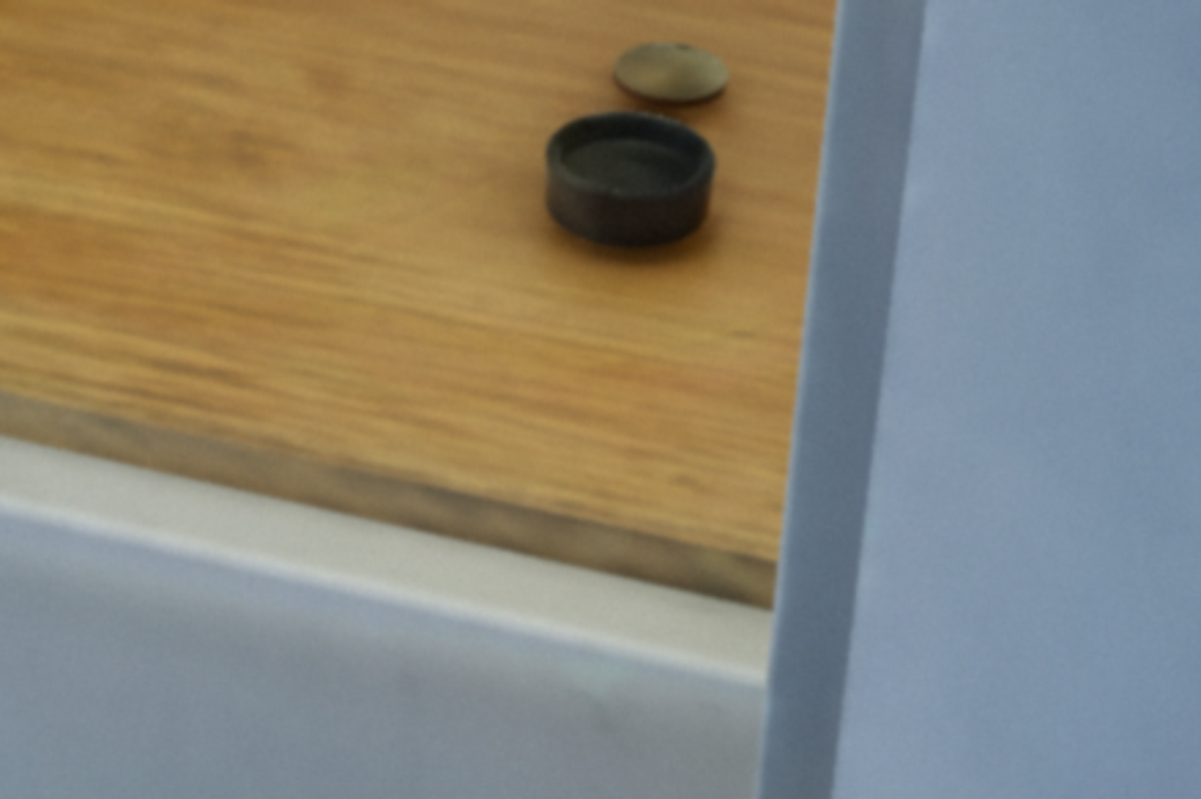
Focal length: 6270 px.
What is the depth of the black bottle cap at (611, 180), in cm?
92.8
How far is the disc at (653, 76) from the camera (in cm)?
98.1
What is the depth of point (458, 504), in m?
0.884
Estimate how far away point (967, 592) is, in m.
0.710
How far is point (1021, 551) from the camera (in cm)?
70.3
